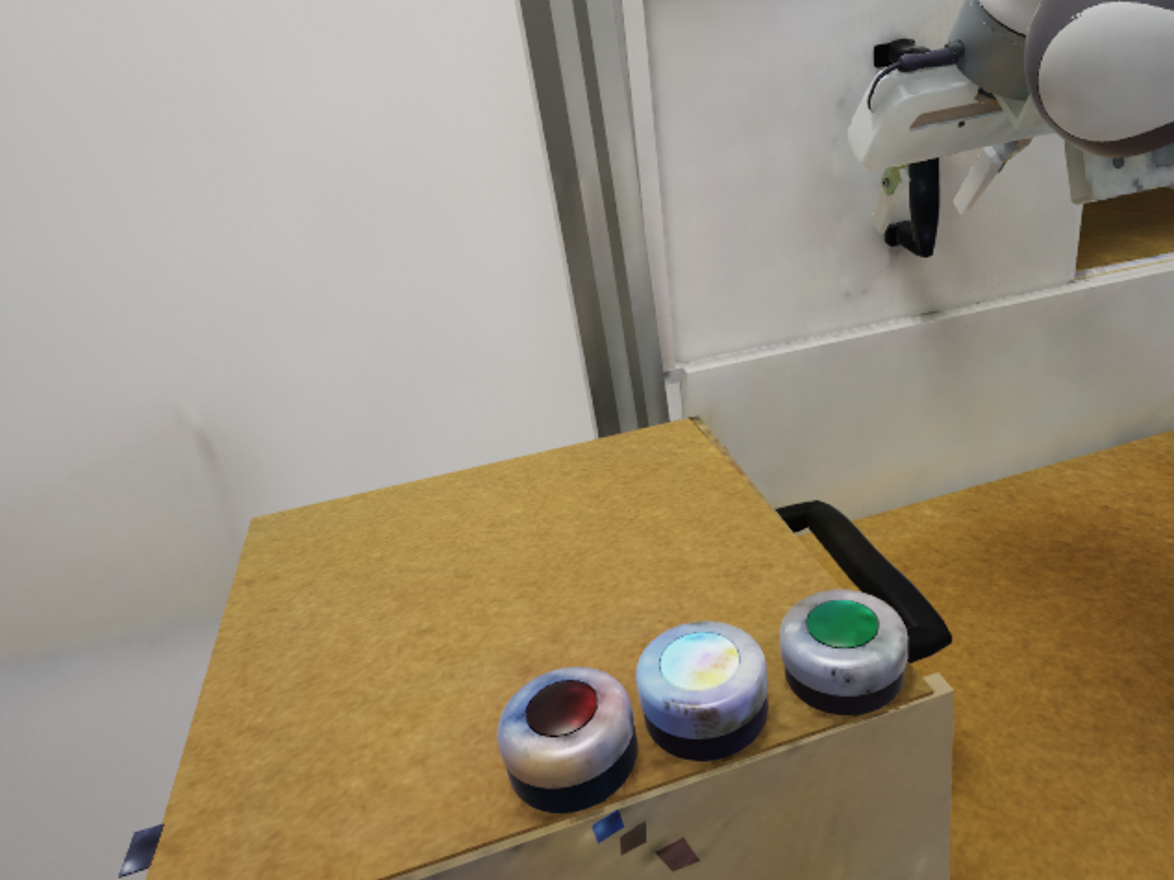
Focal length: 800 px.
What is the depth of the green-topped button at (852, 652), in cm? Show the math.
Actual span ≈ 7.0 cm
Edges: (779, 652), (907, 652)
Span in the image = 907 - 779 = 128 px
Distance from the camera = focal length × actual span / span in the image = 800 × 7.0 / 128 = 43.8 cm
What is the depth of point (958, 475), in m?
0.997
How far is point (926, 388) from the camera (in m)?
0.919
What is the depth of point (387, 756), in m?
0.459
